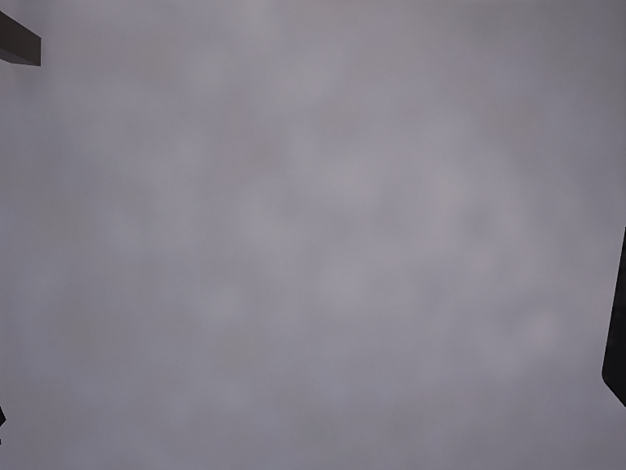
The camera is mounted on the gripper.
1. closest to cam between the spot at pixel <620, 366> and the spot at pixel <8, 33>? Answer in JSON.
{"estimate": "spot at pixel <620, 366>"}
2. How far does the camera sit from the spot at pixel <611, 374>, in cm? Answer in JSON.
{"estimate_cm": 6.8}
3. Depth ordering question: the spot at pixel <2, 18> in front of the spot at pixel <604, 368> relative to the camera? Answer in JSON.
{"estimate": false}
